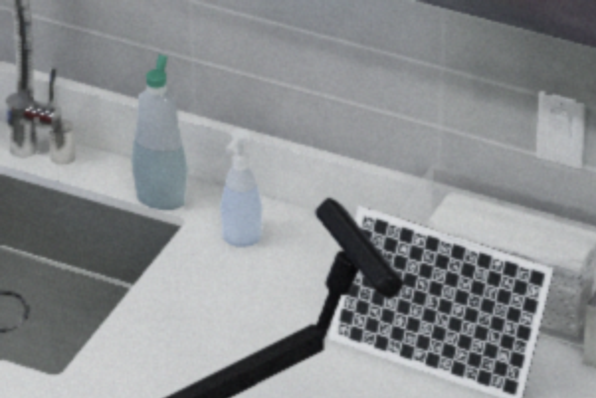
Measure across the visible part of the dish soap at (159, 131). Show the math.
Real span ≈ 7.0 cm
Opposite edges: (134, 131), (180, 131)
Apparent span = 180 - 134 = 46 px
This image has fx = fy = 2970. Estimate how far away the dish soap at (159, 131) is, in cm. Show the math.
Distance = focal length * real span / apparent span = 2970 * 7.0 / 46 = 452.0 cm
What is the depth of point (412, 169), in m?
4.447
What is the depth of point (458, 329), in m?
4.228
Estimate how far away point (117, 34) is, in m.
4.513
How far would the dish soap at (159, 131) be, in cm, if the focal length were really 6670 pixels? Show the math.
Distance = focal length * real span / apparent span = 6670 * 7.0 / 46 = 1015.0 cm
